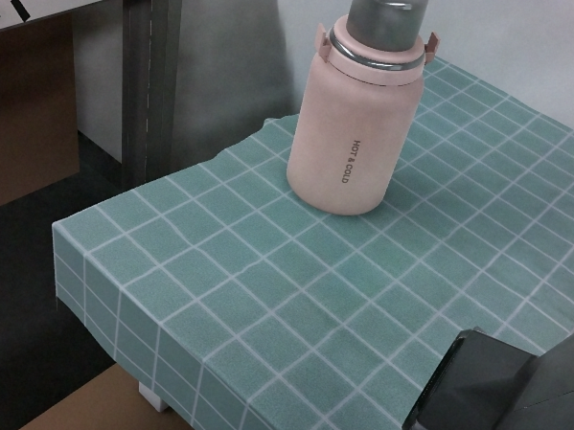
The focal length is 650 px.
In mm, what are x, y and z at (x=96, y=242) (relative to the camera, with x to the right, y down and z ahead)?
(-166, 24, 564)

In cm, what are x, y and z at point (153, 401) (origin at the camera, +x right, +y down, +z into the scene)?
(-15.4, 21.6, 74.8)

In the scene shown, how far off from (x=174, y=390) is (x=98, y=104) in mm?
1202

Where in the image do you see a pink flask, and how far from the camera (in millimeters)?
[345, 92], 556 millimeters

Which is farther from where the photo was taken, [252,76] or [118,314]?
[252,76]

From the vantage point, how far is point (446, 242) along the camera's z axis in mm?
646

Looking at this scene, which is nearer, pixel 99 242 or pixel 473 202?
pixel 99 242

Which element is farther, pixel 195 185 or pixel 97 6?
pixel 97 6

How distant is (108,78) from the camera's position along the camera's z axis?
5.014 feet

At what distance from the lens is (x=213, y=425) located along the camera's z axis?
533 mm

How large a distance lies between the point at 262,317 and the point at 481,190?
0.320 metres

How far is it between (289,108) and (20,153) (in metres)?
0.734

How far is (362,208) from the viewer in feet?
2.115

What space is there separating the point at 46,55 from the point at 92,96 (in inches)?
7.86

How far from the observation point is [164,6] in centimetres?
104.7

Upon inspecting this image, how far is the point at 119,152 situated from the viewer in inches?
64.93

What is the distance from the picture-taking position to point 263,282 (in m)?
0.566

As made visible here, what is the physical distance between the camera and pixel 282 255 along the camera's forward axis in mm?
594
